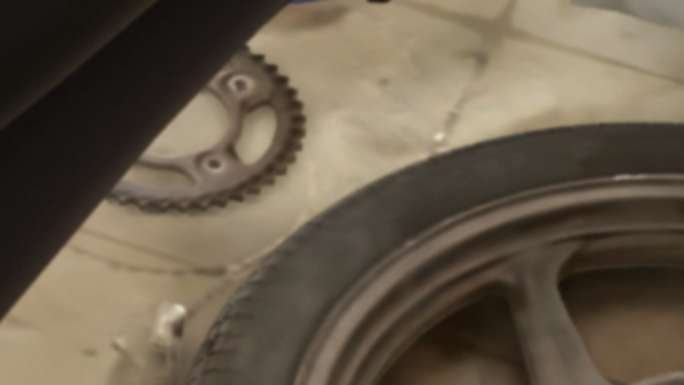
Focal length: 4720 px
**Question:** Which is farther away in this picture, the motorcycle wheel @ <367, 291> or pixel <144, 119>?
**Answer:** The motorcycle wheel @ <367, 291>

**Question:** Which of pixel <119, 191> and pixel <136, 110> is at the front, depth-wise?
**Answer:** Pixel <136, 110>

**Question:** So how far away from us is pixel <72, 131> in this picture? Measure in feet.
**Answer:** 5.9 feet

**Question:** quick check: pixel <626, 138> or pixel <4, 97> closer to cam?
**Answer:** Pixel <4, 97>

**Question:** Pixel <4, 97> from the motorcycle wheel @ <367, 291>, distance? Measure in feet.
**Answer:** 3.3 feet

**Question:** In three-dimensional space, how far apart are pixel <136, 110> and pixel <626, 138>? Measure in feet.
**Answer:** 3.4 feet

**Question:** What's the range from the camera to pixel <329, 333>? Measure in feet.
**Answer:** 8.8 feet

